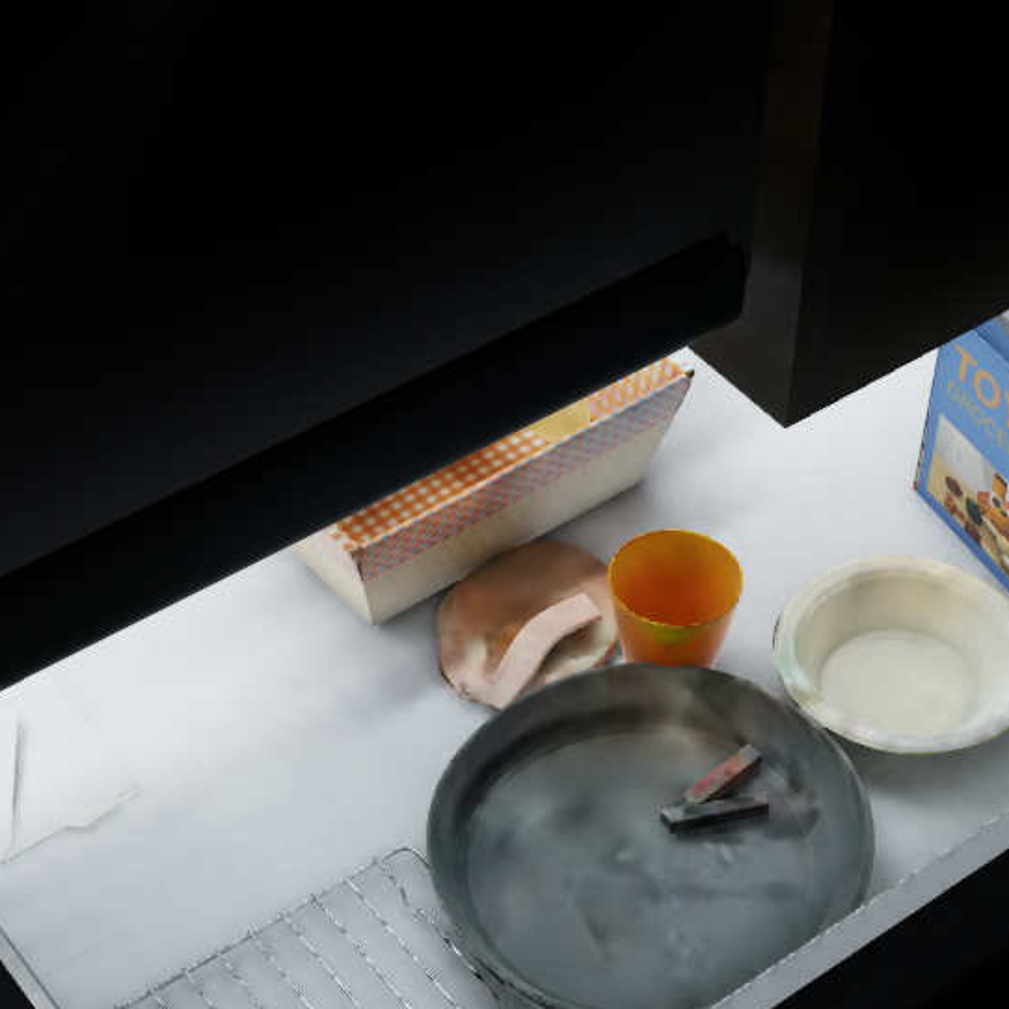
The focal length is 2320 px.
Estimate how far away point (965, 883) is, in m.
1.183
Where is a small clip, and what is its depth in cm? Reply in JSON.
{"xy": [697, 799], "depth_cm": 132.2}
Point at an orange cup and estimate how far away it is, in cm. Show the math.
Location: (687, 589)
Edge pixels: (669, 666), (679, 530)
Apparent size = √((679 - 669)² + (666 - 530)²) = 136 px
True size ≈ 8.4 cm
Depth = focal length × true size / apparent size = 2320 × 8.4 / 136 = 143.3 cm
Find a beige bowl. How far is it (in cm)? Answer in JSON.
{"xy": [861, 650], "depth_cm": 141.8}
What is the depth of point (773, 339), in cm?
80.9
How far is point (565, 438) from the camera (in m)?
1.402
